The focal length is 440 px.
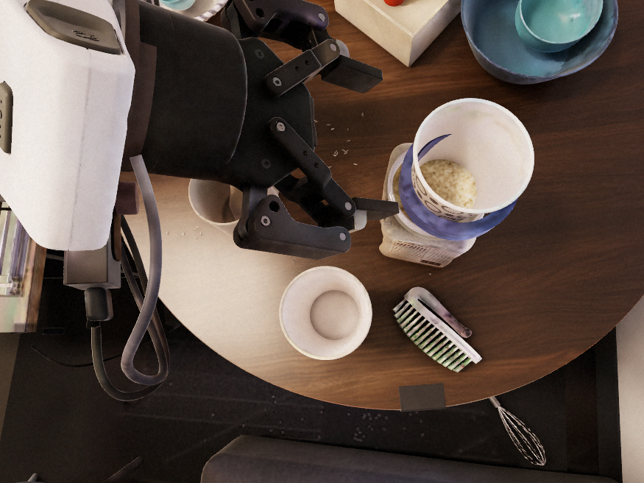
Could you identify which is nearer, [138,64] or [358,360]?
[138,64]

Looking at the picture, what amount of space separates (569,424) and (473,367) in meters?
1.229

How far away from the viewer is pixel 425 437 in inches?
57.89

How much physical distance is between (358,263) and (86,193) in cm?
41.6

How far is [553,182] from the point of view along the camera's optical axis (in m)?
0.522

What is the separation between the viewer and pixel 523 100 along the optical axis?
544 millimetres

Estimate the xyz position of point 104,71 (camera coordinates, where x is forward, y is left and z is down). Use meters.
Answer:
(0.117, 0.057, -0.045)

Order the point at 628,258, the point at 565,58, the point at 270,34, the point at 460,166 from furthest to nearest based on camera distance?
the point at 565,58
the point at 628,258
the point at 460,166
the point at 270,34

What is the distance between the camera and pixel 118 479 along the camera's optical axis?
1.453 meters

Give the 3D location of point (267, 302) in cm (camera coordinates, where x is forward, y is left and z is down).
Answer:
(53.2, 6.6, 7.5)

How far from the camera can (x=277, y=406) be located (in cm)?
154.6

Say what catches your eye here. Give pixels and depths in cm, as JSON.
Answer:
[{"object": "teal scoop", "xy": [553, 27], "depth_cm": 54.8}, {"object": "whisk", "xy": [542, 462], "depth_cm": 135.9}, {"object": "patterned cup", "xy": [478, 142], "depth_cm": 36.4}, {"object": "scrub brush", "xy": [438, 308], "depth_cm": 49.4}]

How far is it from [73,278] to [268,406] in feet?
4.708

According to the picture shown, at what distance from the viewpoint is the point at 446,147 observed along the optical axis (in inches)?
15.27

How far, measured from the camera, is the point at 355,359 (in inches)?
20.02

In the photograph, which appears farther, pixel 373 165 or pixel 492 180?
pixel 373 165

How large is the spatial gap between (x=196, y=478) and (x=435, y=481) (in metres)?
0.853

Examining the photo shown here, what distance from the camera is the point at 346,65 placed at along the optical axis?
0.890 ft
